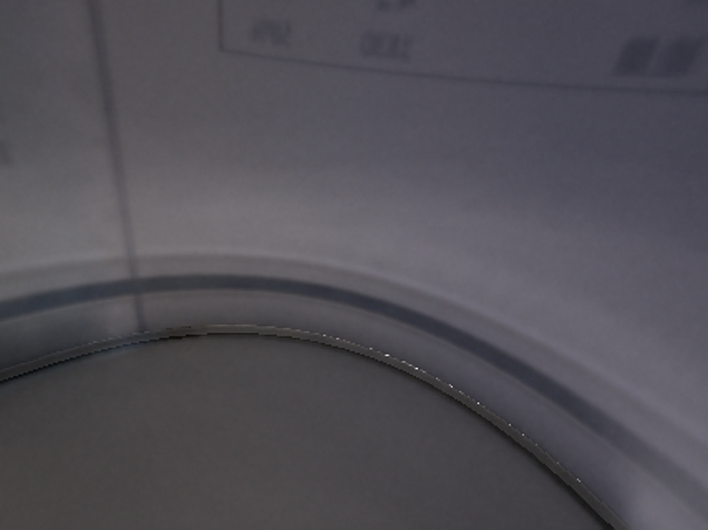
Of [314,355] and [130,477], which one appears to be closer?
[130,477]

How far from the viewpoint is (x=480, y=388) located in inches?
2.68

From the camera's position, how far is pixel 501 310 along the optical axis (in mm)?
62

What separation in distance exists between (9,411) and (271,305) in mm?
47

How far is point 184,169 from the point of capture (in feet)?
0.20

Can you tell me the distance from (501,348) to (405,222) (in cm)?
2.9

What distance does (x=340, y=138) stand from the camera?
0.206 feet

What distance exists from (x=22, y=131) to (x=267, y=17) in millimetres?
42

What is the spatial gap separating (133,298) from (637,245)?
0.09 metres

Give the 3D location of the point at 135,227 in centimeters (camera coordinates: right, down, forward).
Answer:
(-4.2, -0.7, 6.2)

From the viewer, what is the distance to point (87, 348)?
0.07 m

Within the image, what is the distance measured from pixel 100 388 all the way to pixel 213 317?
2.5 centimetres

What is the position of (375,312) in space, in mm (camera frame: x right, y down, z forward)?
(4, 10, 75)

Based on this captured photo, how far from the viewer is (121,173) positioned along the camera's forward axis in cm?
5.8

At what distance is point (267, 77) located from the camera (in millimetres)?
58

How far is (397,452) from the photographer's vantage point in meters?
0.06

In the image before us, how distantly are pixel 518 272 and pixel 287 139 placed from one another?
4.7cm

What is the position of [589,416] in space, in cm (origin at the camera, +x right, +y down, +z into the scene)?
(3.6, 2.3, 5.5)

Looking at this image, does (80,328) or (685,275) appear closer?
(685,275)

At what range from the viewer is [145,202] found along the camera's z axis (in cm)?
6.1
